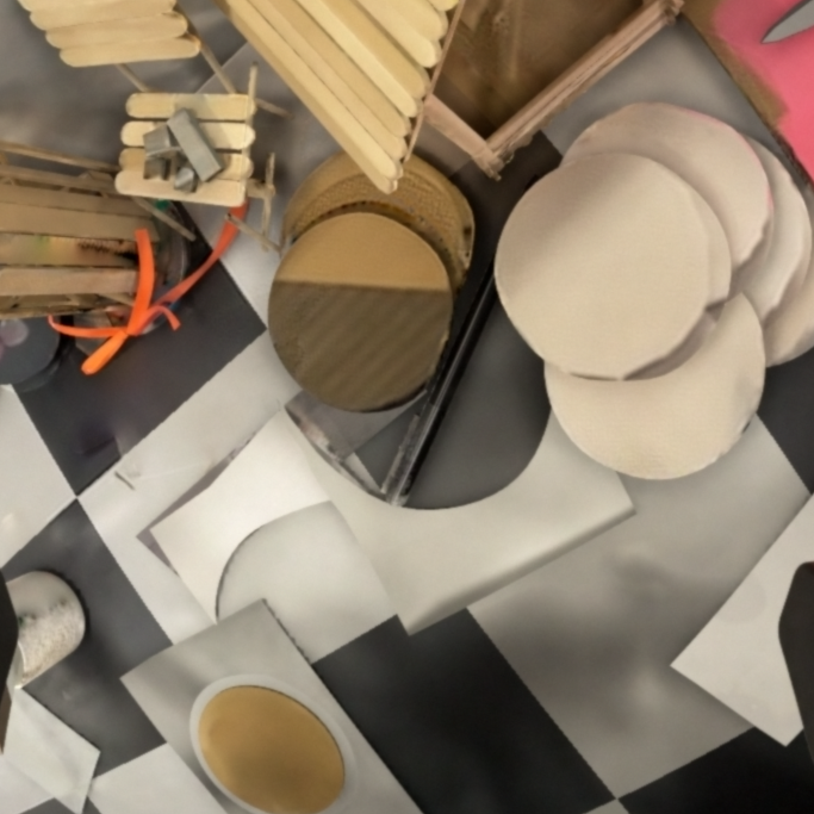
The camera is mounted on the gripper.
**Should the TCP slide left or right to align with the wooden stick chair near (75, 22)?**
Left.

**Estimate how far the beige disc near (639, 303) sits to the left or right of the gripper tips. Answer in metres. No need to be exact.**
0.08 m right.

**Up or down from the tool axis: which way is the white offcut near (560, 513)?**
Down.

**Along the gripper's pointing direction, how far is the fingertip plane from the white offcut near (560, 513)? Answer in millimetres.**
191 mm.

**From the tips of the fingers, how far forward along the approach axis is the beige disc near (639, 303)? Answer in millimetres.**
180 mm.

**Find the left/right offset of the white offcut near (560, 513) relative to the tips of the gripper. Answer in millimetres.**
64 mm right.

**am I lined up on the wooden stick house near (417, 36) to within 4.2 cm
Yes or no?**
No.

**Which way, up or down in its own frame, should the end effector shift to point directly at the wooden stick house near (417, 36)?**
Up.

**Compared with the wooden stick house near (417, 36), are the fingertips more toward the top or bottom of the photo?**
Bottom.

